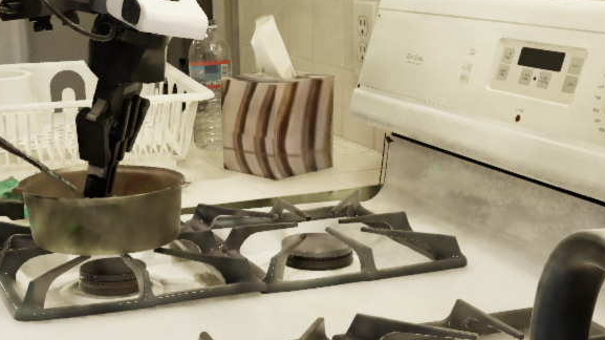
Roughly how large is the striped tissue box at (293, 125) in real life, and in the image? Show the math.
Real span: about 15.3 cm
Edge pixels: (222, 127), (333, 124)
Apparent span = sqrt((333 - 222)^2 + (127 - 124)^2) = 111 px
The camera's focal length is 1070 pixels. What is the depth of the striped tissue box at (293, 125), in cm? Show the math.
Distance from the camera = focal length * real span / apparent span = 1070 * 15.3 / 111 = 147.5 cm
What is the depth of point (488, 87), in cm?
108.8
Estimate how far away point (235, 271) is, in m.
1.014
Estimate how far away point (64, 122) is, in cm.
140.7
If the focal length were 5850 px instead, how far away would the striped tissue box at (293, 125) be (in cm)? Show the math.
Distance from the camera = focal length * real span / apparent span = 5850 * 15.3 / 111 = 806.4 cm
